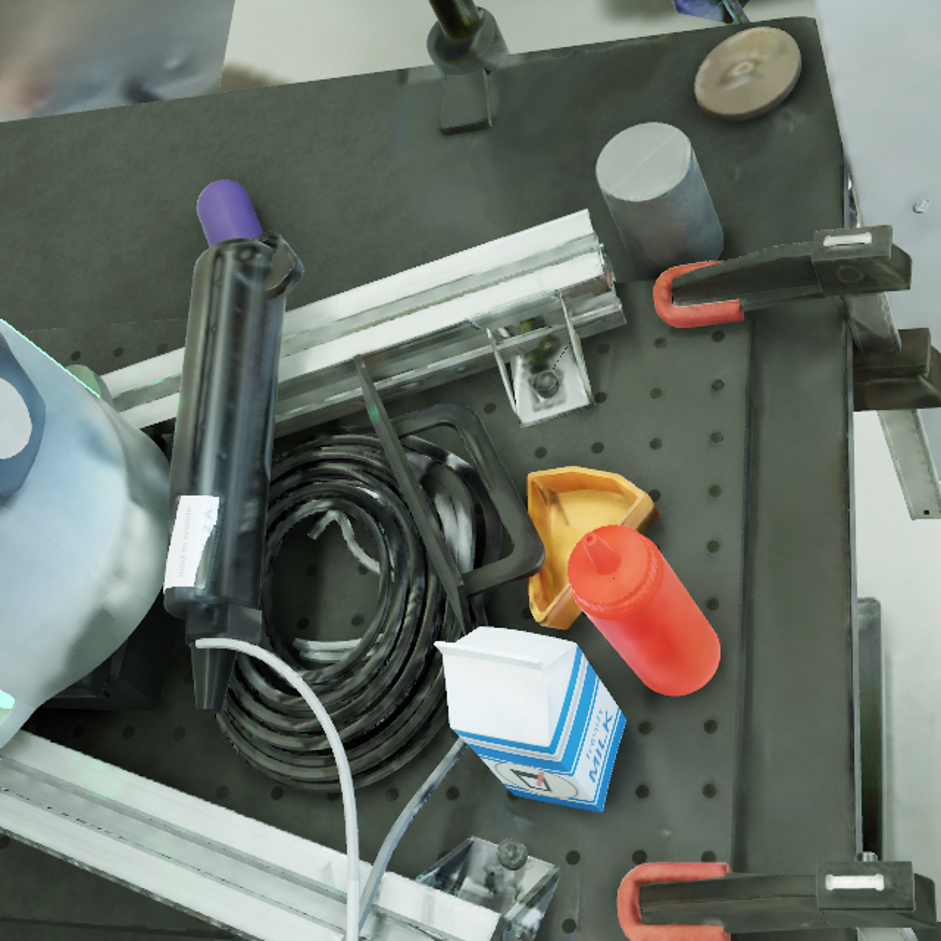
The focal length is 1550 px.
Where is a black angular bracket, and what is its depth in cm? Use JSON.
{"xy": [458, 593], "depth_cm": 58.8}
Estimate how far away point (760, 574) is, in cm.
63.3
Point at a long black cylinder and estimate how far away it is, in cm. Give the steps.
Position in the image: (225, 463)
Opposite edges: (197, 711), (252, 239)
Size in pixels = √((252 - 197)² + (711 - 239)²) = 475 px
Physical size ≈ 20.5 cm
Distance = focal length · physical size / size in pixels = 1550 · 20.5 / 475 = 66.9 cm
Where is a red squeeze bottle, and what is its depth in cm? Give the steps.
Position in the image: (635, 600)
Opposite edges: (607, 638), (680, 582)
Size in pixels = √((680 - 607)² + (638 - 582)²) = 92 px
Physical size ≈ 3.3 cm
Distance = focal length · physical size / size in pixels = 1550 · 3.3 / 92 = 55.6 cm
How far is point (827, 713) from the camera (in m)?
0.596
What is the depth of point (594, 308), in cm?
69.4
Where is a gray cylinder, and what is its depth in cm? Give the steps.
Position in the image: (644, 174)
Opposite edges: (613, 216), (705, 182)
Size in pixels = √((705 - 613)² + (216 - 182)²) = 98 px
Physical size ≈ 4.3 cm
Distance = focal length · physical size / size in pixels = 1550 · 4.3 / 98 = 68.0 cm
